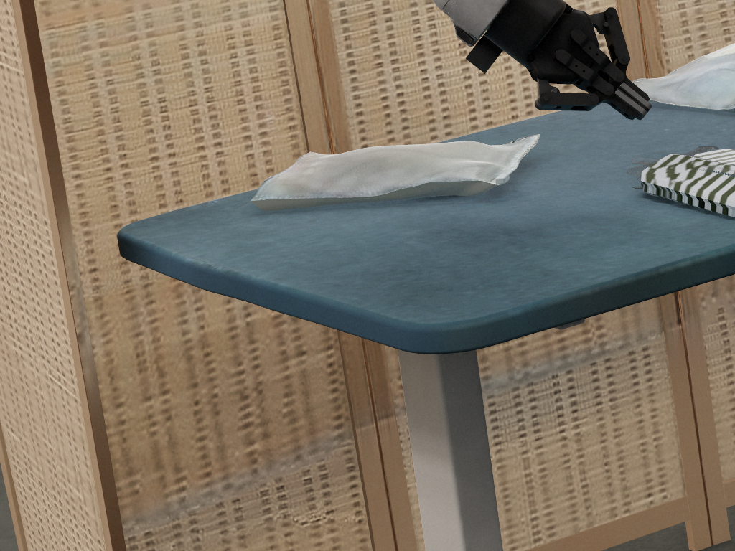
Compare the depth of the spot at pixel (322, 405) and the spot at pixel (66, 375); which is closer to the camera?
1: the spot at pixel (322, 405)
2: the spot at pixel (66, 375)
-> 2
What's the distance to the frosted bag near (420, 170) from the camera position?
1: 2.12 m
2: 3.02 m
-> 2
What is the distance between the camera and the spot at pixel (177, 251)?
1: 0.38 m
2: 0.75 m
3: 1.48 m
4: 2.93 m
-> 4
At what distance from the camera does the spot at pixel (424, 455) appear?
1: 2.93 m
2: 0.67 m
3: 1.40 m
4: 0.32 m
-> 1
Find the depth of the spot at pixel (592, 280).
1: 5.61 m
2: 2.59 m
-> 2
Tell me if the spot at pixel (379, 377) is beyond 6.9 m from the camera.
1: Yes
2: No
-> 2
the spot at pixel (294, 469) further than 5 m from cam
1: Yes
2: No
-> 2
I want to know how far the spot at pixel (66, 375) is from the frosted bag near (420, 170).
1: 0.83 m
2: 0.44 m
-> 2
